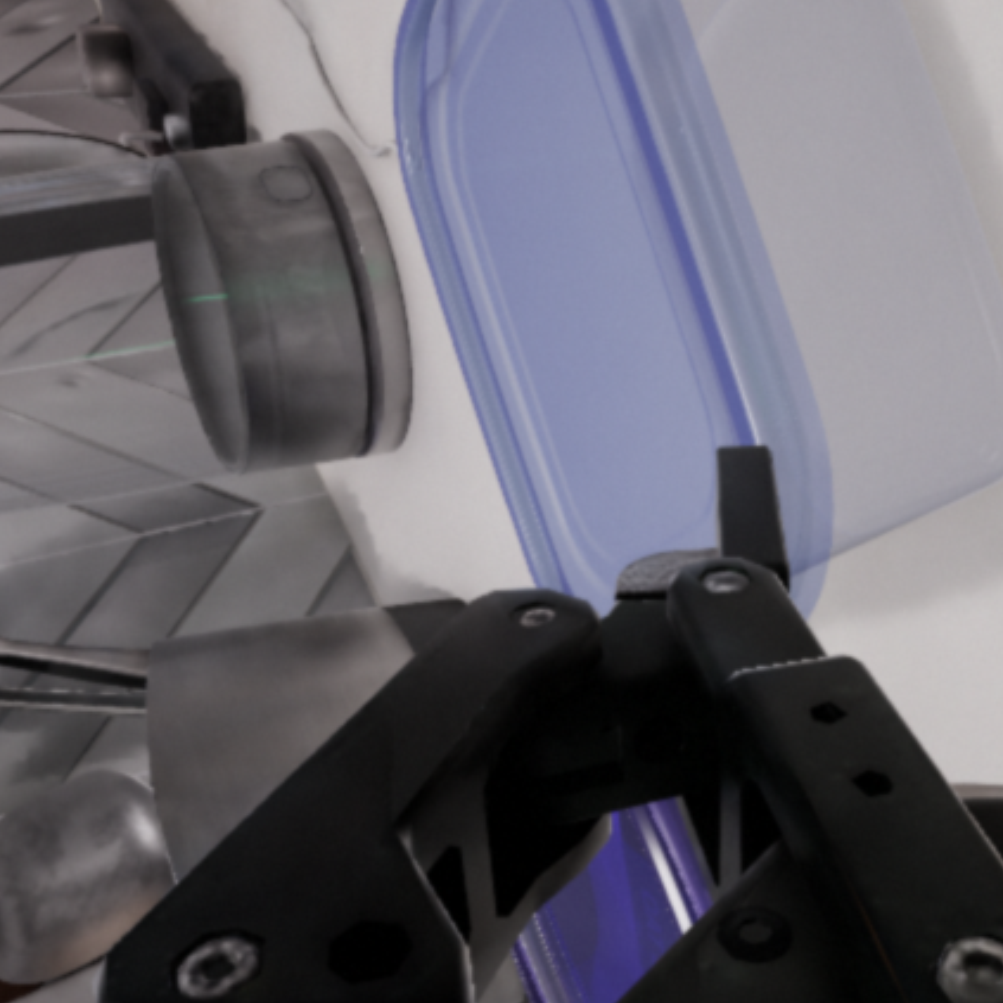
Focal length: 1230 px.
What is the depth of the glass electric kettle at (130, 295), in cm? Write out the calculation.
Physical size ~ 15.1 cm
Endpoints: (130, 149), (130, 494)
Size in the image = 494 - 149 = 345 px
Distance from the camera = focal length * physical size / size in the image = 1230 * 15.1 / 345 = 53.8 cm
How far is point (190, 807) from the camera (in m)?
0.47
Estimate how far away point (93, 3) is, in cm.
103.2
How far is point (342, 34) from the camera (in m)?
0.53
